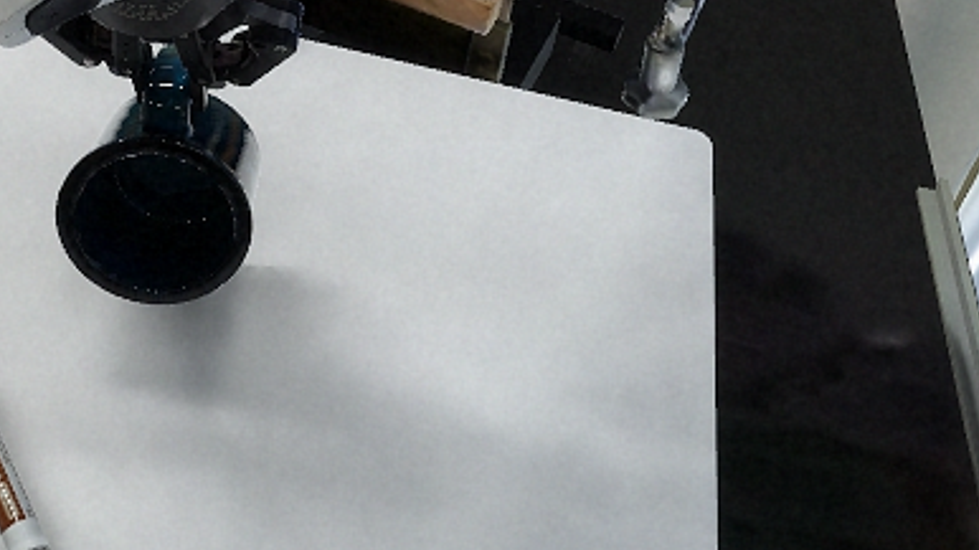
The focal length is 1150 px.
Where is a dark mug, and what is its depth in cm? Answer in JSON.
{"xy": [158, 242], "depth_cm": 70.0}
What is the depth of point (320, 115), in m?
0.875
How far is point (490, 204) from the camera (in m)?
0.847
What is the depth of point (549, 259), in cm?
82.0
